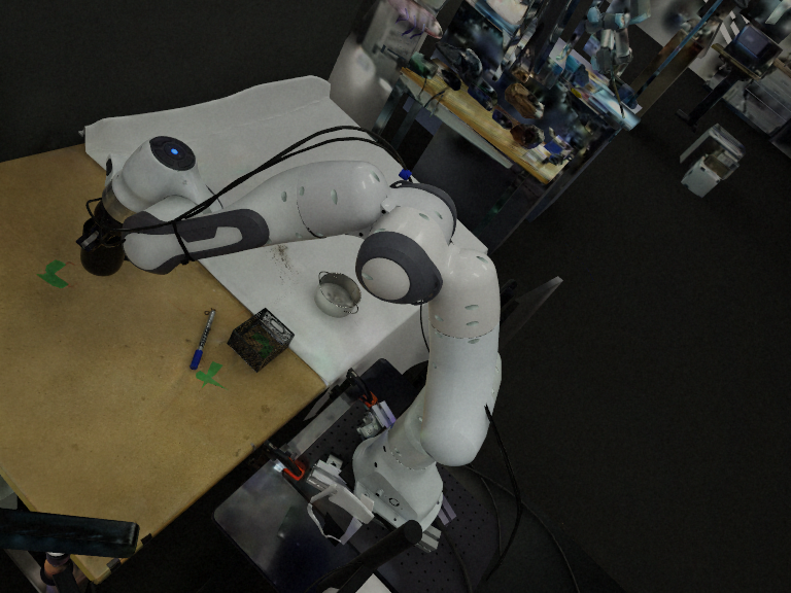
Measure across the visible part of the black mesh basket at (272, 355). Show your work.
True size ~ 11.2 cm
Edges: (244, 322), (278, 356)
Size in the image = sqrt((278 - 244)**2 + (356 - 322)**2) = 48 px
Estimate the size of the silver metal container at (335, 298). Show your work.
True size ~ 12.7 cm
Edges: (315, 289), (360, 300)
Size in the image = sqrt((360 - 315)**2 + (300 - 289)**2) = 46 px
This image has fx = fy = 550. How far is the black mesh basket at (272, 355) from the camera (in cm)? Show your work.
Depth = focal length * true size / size in the image = 550 * 11.2 / 48 = 128.3 cm
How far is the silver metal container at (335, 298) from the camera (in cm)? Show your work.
Depth = focal length * true size / size in the image = 550 * 12.7 / 46 = 151.8 cm
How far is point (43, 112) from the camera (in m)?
1.325
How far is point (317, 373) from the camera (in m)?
1.343
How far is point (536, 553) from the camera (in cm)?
131.2
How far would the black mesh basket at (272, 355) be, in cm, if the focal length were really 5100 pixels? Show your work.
Depth = focal length * true size / size in the image = 5100 * 11.2 / 48 = 1190.0 cm
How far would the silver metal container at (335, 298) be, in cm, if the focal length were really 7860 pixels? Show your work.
Depth = focal length * true size / size in the image = 7860 * 12.7 / 46 = 2170.0 cm
